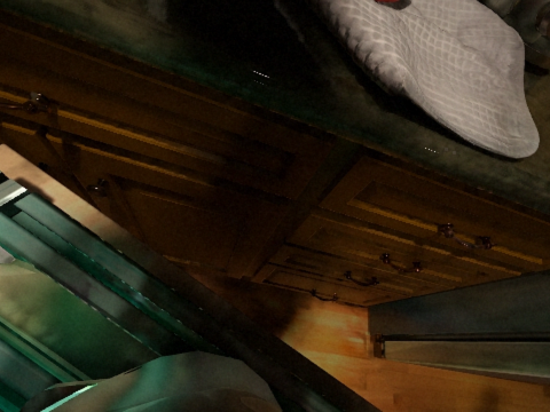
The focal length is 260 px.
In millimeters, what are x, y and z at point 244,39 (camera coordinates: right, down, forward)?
(-25, -145, 228)

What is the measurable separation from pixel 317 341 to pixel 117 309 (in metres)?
0.971

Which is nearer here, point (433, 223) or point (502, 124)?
point (502, 124)

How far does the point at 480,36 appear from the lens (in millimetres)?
343

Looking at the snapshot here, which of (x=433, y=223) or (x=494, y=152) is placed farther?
(x=433, y=223)

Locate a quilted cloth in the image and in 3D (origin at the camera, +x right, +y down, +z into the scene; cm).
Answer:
[468,58], at (25.7, -19.5, 31.8)

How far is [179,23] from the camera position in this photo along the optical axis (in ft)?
0.703

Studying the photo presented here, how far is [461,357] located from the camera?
631 millimetres

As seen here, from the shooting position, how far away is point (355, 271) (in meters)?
0.640

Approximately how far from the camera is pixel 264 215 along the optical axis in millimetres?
453

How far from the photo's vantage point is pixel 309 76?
230mm

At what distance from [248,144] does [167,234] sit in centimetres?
41.2

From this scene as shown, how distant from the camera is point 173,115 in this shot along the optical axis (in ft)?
0.971

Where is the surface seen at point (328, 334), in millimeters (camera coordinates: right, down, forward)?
(222, 523, 1023)

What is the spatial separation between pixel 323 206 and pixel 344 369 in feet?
2.921

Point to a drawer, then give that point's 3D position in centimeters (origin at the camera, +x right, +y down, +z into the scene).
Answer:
[297, 282], at (7.8, 24.8, 82.9)

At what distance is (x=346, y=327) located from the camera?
105.2 centimetres

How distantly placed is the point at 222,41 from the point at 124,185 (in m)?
0.347

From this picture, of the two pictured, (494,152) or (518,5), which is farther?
(518,5)
